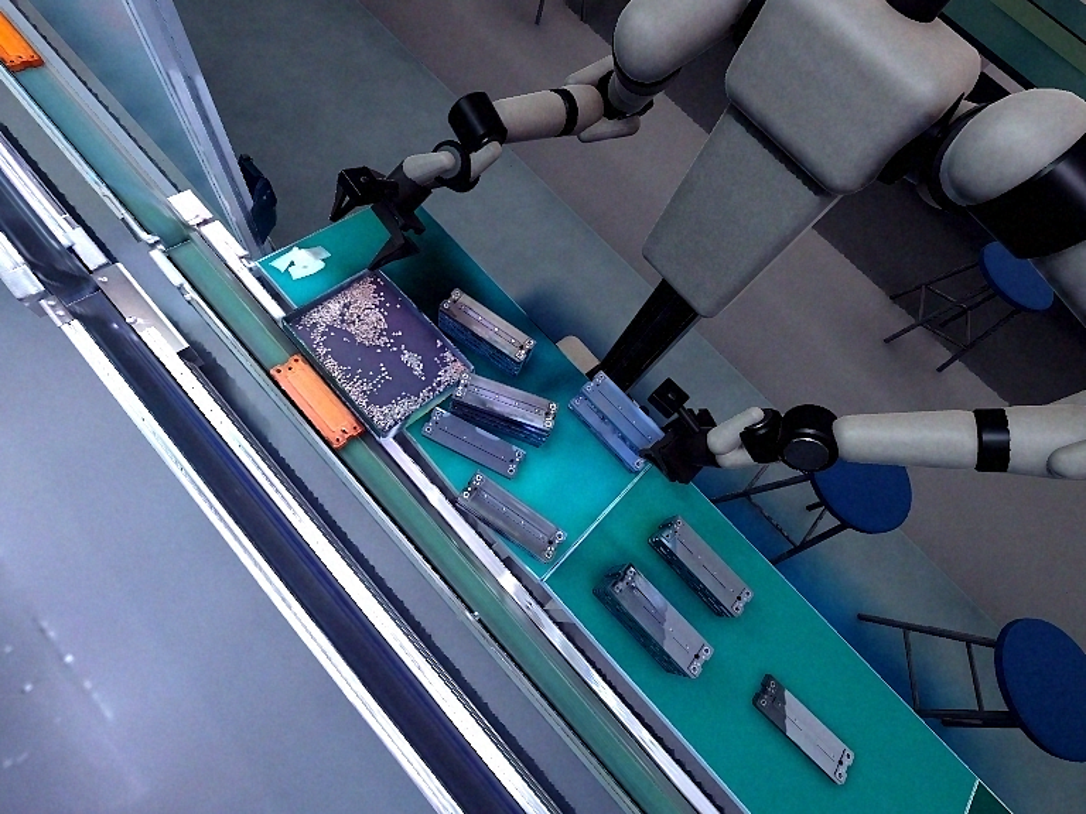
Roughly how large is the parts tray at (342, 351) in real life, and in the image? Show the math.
Real span ~ 27.4 cm
Edges: (328, 290), (431, 408)
Apparent span = sqrt((431 - 328)**2 + (408 - 290)**2) = 157 px
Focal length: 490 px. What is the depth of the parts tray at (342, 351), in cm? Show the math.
Depth = focal length * real span / apparent span = 490 * 27.4 / 157 = 85.5 cm
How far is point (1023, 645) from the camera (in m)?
1.258
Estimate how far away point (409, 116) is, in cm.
206.6
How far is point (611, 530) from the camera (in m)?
0.807
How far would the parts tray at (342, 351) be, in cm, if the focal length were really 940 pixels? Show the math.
Depth = focal length * real span / apparent span = 940 * 27.4 / 157 = 164.1 cm
